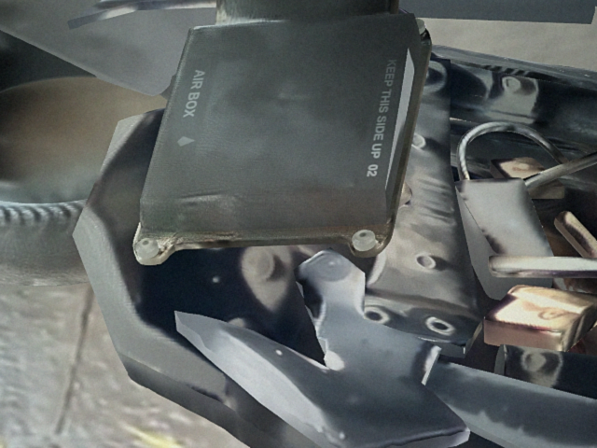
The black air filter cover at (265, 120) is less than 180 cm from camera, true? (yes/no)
Yes.
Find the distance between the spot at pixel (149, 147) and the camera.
115.3 cm.
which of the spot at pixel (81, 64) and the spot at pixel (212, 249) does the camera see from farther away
The spot at pixel (81, 64).
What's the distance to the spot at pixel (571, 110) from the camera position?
119.9 cm.
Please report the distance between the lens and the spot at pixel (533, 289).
110.7 cm.
